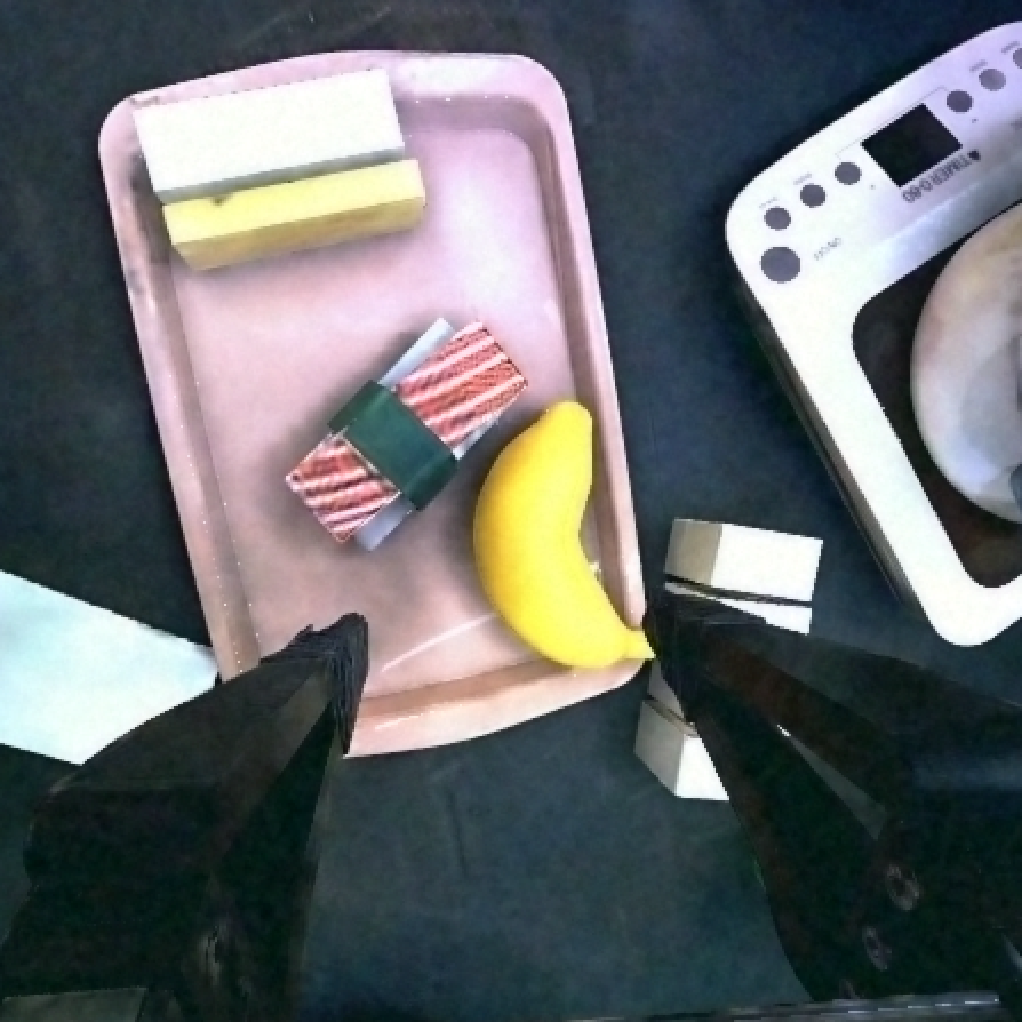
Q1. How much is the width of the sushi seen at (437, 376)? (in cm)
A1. 4.0 centimetres.

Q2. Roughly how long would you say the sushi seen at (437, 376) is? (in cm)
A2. 7.6 centimetres.

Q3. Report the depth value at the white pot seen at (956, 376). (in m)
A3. 0.192 metres.

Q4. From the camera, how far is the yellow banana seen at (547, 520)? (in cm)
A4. 20.3 centimetres.

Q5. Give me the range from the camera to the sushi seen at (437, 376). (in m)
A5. 0.193 metres.

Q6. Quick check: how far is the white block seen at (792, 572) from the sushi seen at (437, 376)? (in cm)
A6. 13.2 centimetres.

